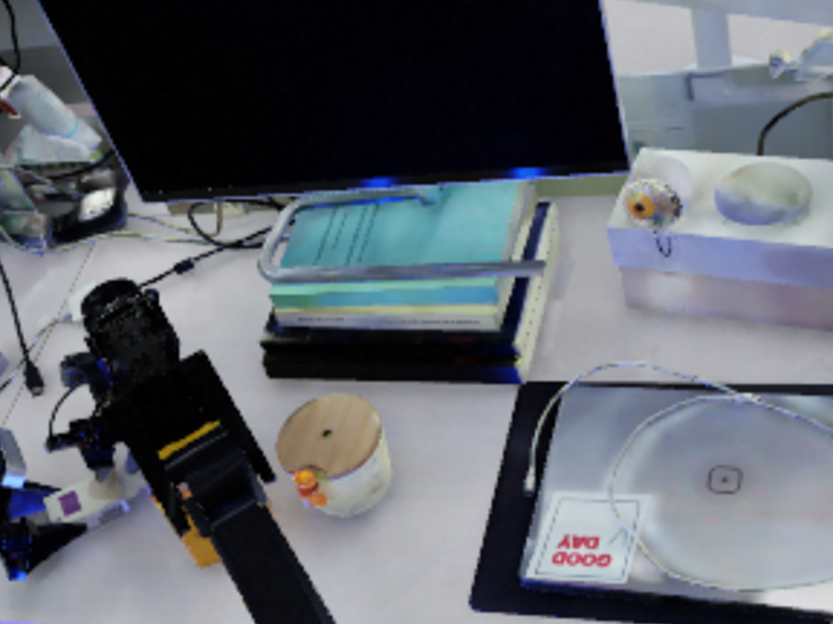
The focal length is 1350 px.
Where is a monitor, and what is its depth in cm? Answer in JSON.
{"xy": [351, 24], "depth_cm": 122.1}
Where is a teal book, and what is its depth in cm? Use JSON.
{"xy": [415, 235], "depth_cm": 143.2}
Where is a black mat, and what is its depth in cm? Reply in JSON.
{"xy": [504, 585], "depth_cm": 123.4}
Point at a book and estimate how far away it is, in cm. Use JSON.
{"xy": [470, 319], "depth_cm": 137.5}
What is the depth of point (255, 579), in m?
0.999
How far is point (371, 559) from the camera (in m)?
1.299
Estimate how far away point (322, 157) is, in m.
1.354
